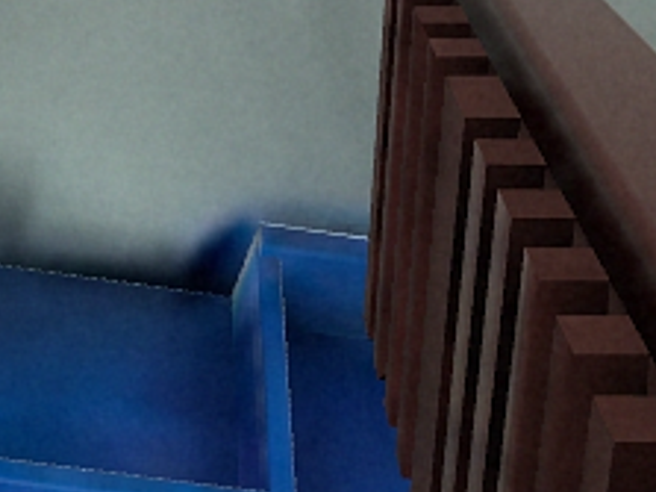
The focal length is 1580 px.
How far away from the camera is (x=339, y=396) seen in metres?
0.161

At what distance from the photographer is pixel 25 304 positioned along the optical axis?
0.157m

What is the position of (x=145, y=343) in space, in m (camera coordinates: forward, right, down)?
(0.159, -0.018, 0.010)

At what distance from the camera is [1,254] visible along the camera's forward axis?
0.161 metres

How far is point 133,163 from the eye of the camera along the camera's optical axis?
0.500 ft

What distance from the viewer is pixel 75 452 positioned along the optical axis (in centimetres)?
14.7

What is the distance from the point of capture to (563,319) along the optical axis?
0.148ft

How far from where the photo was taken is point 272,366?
147 millimetres

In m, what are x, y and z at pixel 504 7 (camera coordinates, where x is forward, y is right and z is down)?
(0.065, 0.007, -0.010)

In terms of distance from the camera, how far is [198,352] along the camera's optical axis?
160mm

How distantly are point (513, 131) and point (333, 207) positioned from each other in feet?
0.332

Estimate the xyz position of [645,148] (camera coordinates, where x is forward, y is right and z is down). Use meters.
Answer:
(0.053, 0.010, -0.003)

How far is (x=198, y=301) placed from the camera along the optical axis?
16.4cm
